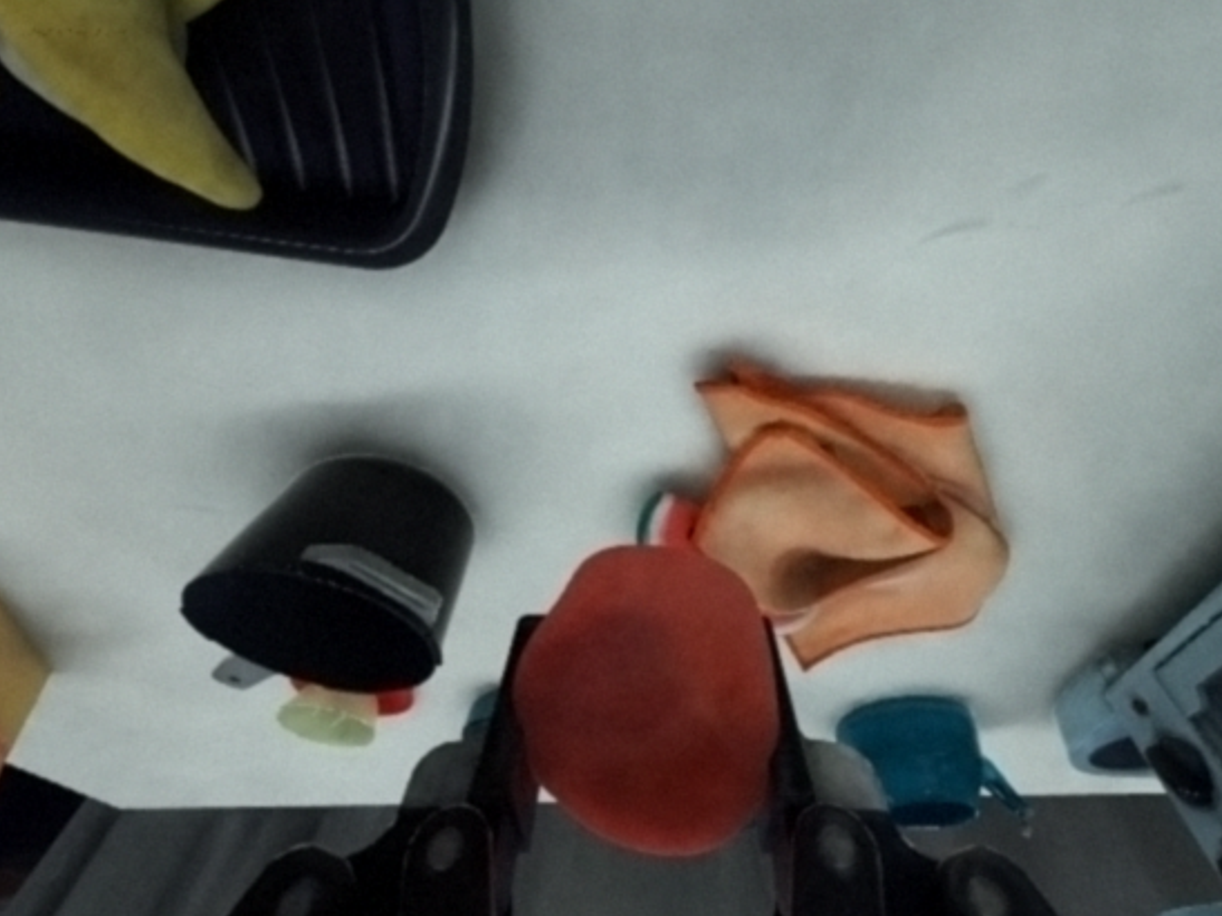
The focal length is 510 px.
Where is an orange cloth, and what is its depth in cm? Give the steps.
Pixel: (805, 501)
Opposite edges: (692, 537), (980, 455)
Size in the image = √((980 − 692)² + (537 − 455)²) = 299 px
Real size ≈ 15.2 cm
Distance from the camera = focal length × real size ÷ size in the image = 510 × 15.2 ÷ 299 = 25.9 cm
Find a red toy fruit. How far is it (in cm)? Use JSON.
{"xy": [675, 765], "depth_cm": 7.6}
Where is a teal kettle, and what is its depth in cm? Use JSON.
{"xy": [919, 740], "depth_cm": 42.1}
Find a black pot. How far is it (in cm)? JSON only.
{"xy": [396, 541], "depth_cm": 24.2}
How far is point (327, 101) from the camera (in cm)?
17.4
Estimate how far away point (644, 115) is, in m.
0.178
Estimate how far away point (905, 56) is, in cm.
16.6
